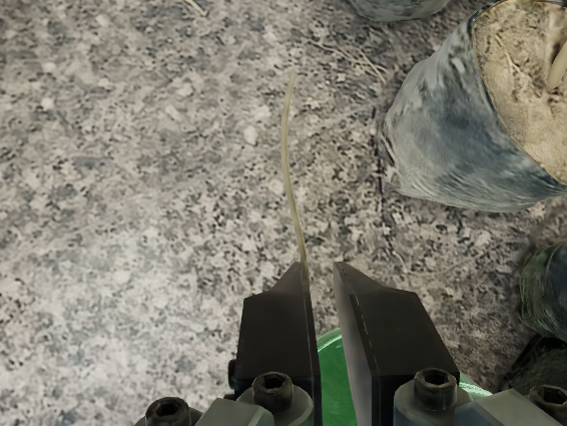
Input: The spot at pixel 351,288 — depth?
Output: 108 millimetres
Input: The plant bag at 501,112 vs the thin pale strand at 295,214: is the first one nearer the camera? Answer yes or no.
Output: No
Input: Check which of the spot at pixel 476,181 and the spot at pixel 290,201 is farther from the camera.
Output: The spot at pixel 476,181
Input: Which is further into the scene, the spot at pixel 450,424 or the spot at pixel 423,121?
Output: The spot at pixel 423,121
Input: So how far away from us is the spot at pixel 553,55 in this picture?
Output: 283 millimetres
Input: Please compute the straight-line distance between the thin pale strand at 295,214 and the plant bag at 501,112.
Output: 179 millimetres
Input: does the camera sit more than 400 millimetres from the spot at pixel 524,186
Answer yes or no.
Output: No
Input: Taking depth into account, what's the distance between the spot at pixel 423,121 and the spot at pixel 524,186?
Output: 70 millimetres
